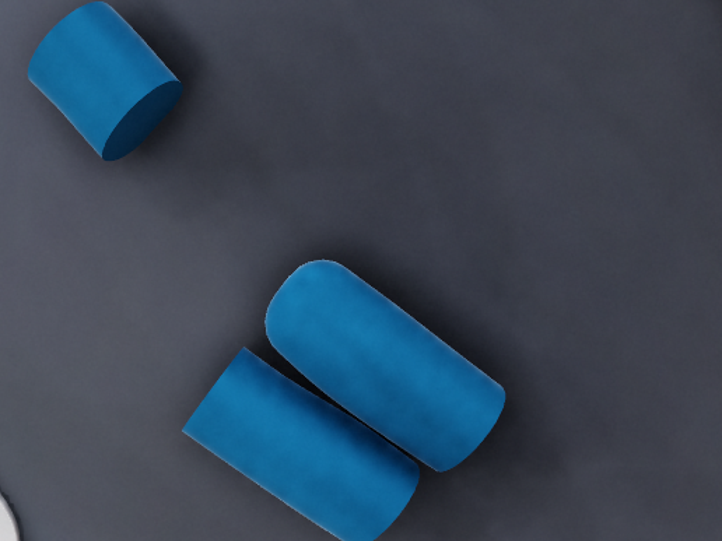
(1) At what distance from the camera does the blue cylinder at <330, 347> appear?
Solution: Its depth is about 119 mm.
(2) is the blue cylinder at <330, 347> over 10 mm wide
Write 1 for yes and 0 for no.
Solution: 1
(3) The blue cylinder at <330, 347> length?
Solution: Around 60 mm, longest side.
